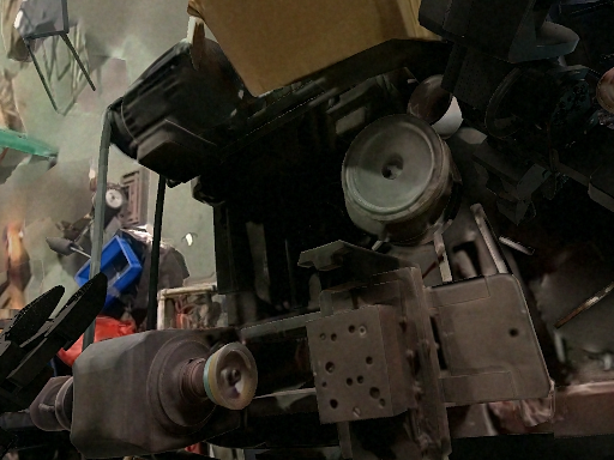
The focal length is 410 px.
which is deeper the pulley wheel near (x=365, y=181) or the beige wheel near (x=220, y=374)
the pulley wheel
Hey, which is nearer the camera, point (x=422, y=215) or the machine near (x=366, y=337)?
the machine near (x=366, y=337)
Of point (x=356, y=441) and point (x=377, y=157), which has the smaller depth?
point (x=356, y=441)
